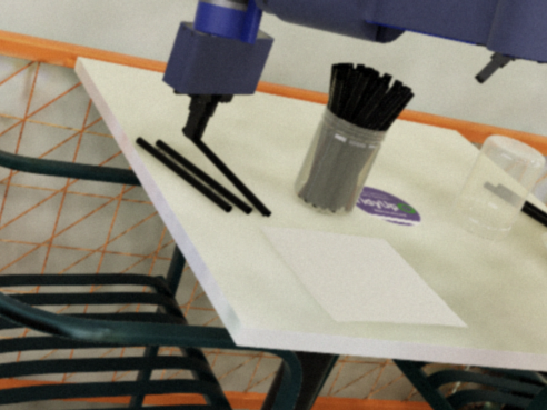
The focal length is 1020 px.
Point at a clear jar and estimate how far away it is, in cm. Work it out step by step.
Pixel: (489, 206)
Endpoints: (474, 233), (520, 142)
Size in the image = sqrt((520 - 474)**2 + (233 - 142)**2) = 102 px
Physical size ~ 15.5 cm
Depth = focal length * physical size / size in the image = 1020 * 15.5 / 102 = 155.0 cm
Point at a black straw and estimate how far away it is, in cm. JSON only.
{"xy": [196, 138], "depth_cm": 145.7}
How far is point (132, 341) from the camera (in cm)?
129.5
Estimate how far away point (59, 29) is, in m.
1.74
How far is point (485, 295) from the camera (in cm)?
137.8
